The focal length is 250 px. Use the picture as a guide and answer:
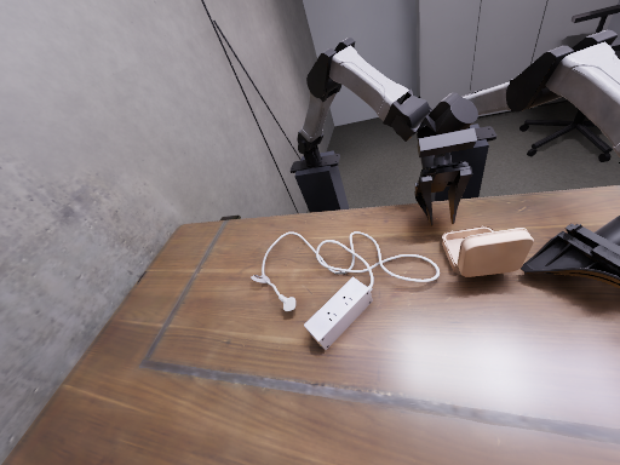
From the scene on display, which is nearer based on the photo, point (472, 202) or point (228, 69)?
point (472, 202)

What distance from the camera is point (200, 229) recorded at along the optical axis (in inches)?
36.25

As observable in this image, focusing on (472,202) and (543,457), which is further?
(472,202)

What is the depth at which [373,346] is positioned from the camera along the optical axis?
46.7 cm

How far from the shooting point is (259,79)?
159.9cm

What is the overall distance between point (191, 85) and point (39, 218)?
77.7cm

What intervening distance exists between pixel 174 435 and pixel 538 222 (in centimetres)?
84.3

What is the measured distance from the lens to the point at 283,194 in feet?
6.00

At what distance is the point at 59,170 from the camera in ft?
2.16

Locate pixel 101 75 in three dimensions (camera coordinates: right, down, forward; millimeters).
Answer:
(-632, -475, 760)

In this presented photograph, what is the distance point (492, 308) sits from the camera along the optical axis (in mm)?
450

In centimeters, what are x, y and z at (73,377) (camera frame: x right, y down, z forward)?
(-59.9, 36.6, 63.5)

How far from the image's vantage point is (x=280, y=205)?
176.8cm

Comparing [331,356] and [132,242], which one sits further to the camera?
[132,242]

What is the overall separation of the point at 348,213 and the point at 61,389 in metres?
0.86

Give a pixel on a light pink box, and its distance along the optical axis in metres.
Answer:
[476, 254], 0.422 metres

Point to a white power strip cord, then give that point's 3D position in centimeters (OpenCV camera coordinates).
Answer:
(288, 305), at (-4.6, 15.9, 54.4)

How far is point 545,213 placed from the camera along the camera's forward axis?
0.54 m

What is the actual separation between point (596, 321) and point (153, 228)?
1130 mm
